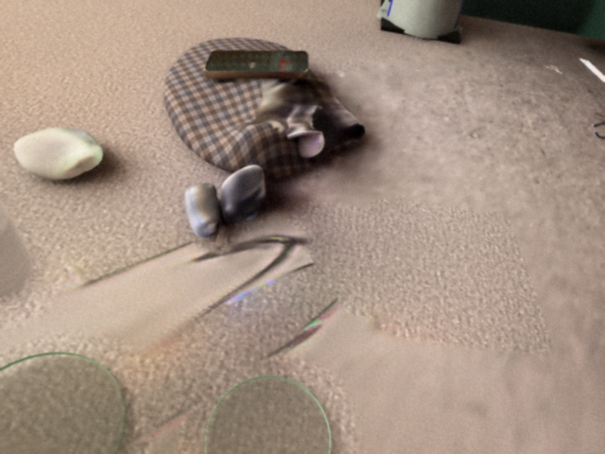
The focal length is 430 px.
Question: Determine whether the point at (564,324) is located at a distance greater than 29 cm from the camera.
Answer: Yes

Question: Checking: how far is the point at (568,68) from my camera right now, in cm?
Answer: 90.3 cm

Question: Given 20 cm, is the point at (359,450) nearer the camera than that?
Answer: No

